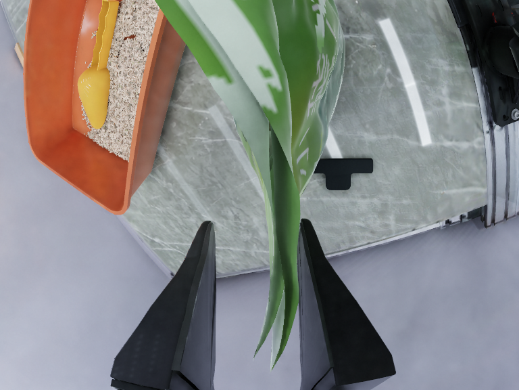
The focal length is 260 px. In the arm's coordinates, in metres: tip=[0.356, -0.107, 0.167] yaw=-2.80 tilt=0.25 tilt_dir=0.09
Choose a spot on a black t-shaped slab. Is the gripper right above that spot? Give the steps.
Black t-shaped slab: at (344, 168)
Where the gripper would land: (295, 134)
Gap right in the picture ~ 0.067 m
Gap up in the picture ~ -0.069 m
Picture right, in the arm's axes = (cos(yaw), sin(yaw)) = (cos(-2.80), sin(-2.80)) = (-0.942, -0.335)
Picture up, in the arm's axes = (-sin(yaw), cos(yaw)) = (0.335, -0.942)
Move = gap right * picture right + gap up * picture up = 0.067 * (-0.942, -0.335) + (-0.069) * (0.335, -0.942) = (-0.086, 0.043) m
Target = tip + move = (0.356, -0.107) + (-0.086, 0.043) = (0.270, -0.064) m
Length of the move = sqrt((-0.086)**2 + 0.043**2) = 0.096 m
Lined up (within 0.02 m)? 0.096 >= 0.02, so no
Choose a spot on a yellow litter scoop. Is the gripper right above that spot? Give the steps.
Yellow litter scoop: at (94, 78)
Where the gripper would land: (295, 134)
Gap right in the picture ~ -0.313 m
Gap up in the picture ~ 0.066 m
Picture right, in the arm's axes = (cos(yaw), sin(yaw)) = (cos(-2.80), sin(-2.80)) = (-0.942, -0.335)
Picture up, in the arm's axes = (-sin(yaw), cos(yaw)) = (0.335, -0.942)
Move = gap right * picture right + gap up * picture up = -0.313 * (-0.942, -0.335) + 0.066 * (0.335, -0.942) = (0.317, 0.043) m
Target = tip + move = (0.356, -0.107) + (0.317, 0.043) = (0.673, -0.064) m
Length of the move = sqrt(0.317**2 + 0.043**2) = 0.320 m
Lined up (within 0.02 m)? 0.320 >= 0.02, so no
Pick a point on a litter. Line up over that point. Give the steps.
Litter: at (124, 21)
Where the gripper would land: (295, 134)
Gap right in the picture ~ -0.259 m
Gap up in the picture ~ 0.146 m
Picture right, in the arm's axes = (cos(yaw), sin(yaw)) = (cos(-2.80), sin(-2.80)) = (-0.942, -0.335)
Picture up, in the arm's axes = (-sin(yaw), cos(yaw)) = (0.335, -0.942)
Move = gap right * picture right + gap up * picture up = -0.259 * (-0.942, -0.335) + 0.146 * (0.335, -0.942) = (0.293, -0.051) m
Target = tip + move = (0.356, -0.107) + (0.293, -0.051) = (0.649, -0.158) m
Length of the move = sqrt(0.293**2 + (-0.051)**2) = 0.297 m
Lined up before the move (within 0.02 m)? 0.297 >= 0.02, so no
